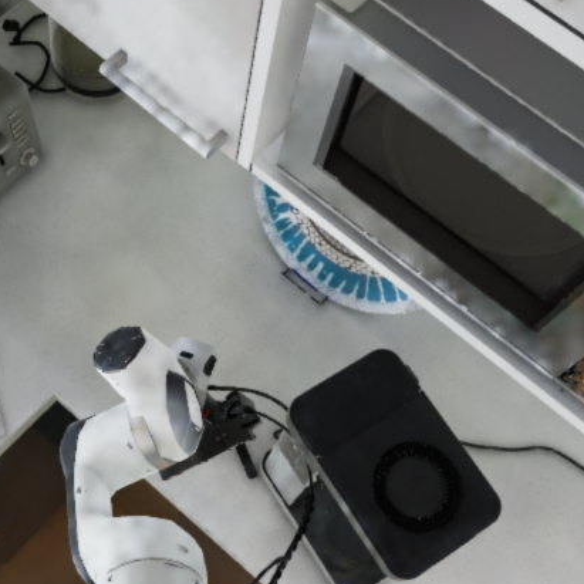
> Which lies at a shorter distance from the camera: the surface at <176, 411> or the surface at <331, 63>?
(A) the surface at <331, 63>
(B) the surface at <176, 411>
(A)
> Between the surface at <331, 63> and the surface at <176, 411>, how far is it?
(A) 45 cm
(B) 97 cm
(A)
> Depth reading at the surface at <496, 499>?
(A) 103 cm
(B) 223 cm
(A)
